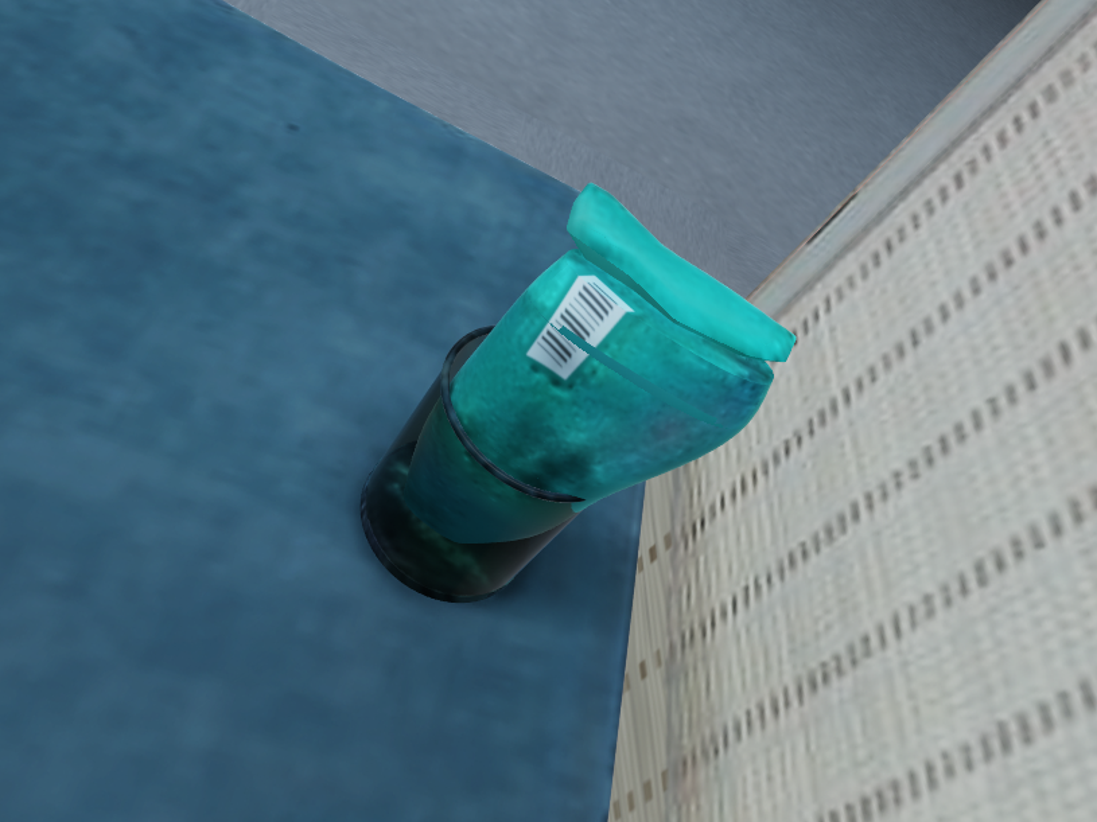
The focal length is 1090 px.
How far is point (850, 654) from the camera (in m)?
0.529
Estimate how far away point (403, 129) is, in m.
0.677
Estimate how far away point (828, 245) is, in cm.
63.9
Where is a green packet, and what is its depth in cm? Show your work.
Pixel: (590, 423)
Endpoints: (514, 303), (721, 445)
Apparent span = sqrt((721 - 514)^2 + (445 - 303)^2) = 251 px
Actual span: about 9.5 cm
Distance = focal length * actual span / apparent span = 1090 * 9.5 / 251 = 41.3 cm
